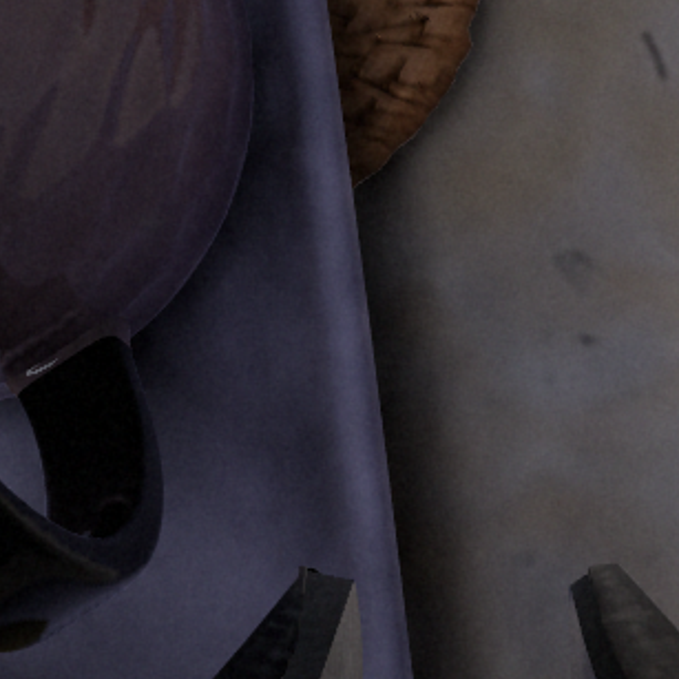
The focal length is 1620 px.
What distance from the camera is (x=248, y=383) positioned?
214mm

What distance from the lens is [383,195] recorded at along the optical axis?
0.223 m

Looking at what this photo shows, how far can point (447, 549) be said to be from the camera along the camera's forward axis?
0.699 feet

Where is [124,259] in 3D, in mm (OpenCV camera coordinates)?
(-25, -9, 191)

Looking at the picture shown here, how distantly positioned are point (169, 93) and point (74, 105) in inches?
0.83

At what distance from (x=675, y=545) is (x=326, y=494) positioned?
0.147 ft

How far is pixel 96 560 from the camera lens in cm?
15.1

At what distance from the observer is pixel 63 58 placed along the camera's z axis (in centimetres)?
15.5

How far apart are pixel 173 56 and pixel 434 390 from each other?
0.200 ft

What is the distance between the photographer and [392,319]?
22.0 cm

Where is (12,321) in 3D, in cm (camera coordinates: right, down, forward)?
(-3.6, -0.2, 18.2)

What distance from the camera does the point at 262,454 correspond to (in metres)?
0.212

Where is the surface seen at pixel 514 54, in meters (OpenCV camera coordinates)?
(0.024, -0.039, 0.222)

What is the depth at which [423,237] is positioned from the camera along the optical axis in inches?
8.69

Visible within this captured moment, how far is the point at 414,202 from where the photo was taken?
0.728 ft
